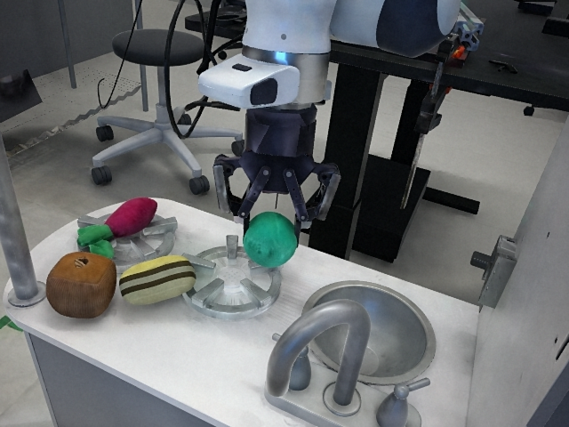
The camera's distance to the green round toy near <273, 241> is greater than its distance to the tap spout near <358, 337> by 0.127 m.
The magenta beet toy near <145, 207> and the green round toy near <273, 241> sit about 0.212 m from each other.
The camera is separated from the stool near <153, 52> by 1.461 m.
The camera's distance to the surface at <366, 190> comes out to 1.487 m.
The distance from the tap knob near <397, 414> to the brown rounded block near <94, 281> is 0.349 m.
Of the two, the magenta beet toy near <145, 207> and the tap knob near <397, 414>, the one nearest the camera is the tap knob.
